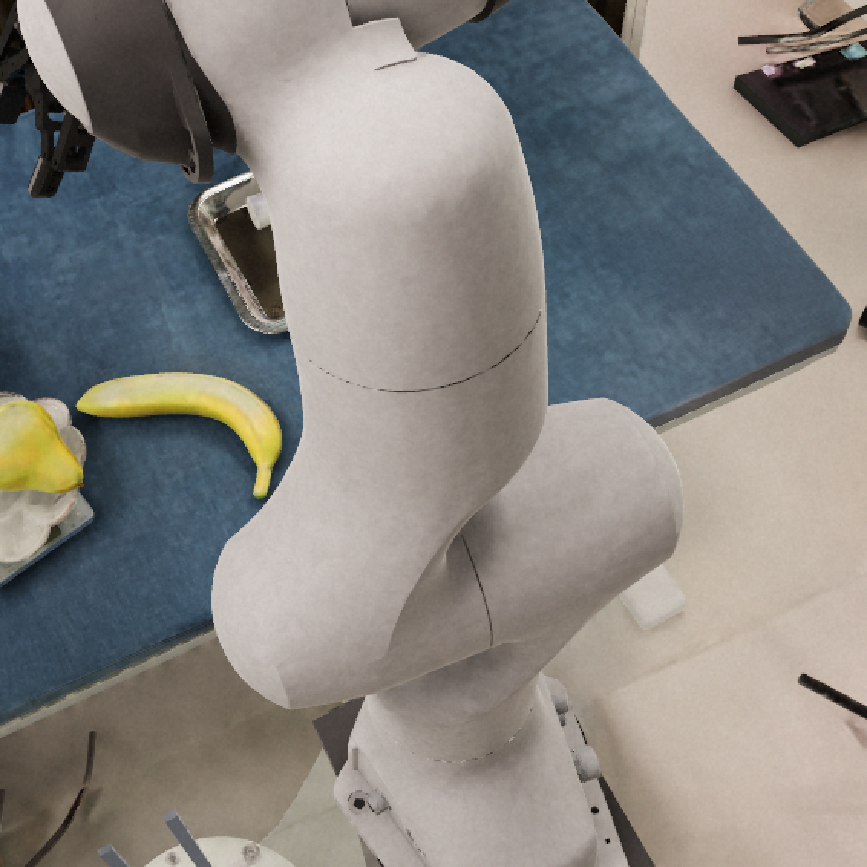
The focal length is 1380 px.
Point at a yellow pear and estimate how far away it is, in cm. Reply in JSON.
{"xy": [14, 458], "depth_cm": 108.1}
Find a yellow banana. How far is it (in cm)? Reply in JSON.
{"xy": [163, 395], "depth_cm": 117.8}
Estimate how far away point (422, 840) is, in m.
0.909
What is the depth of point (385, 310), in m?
0.519
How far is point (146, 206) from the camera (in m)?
1.331
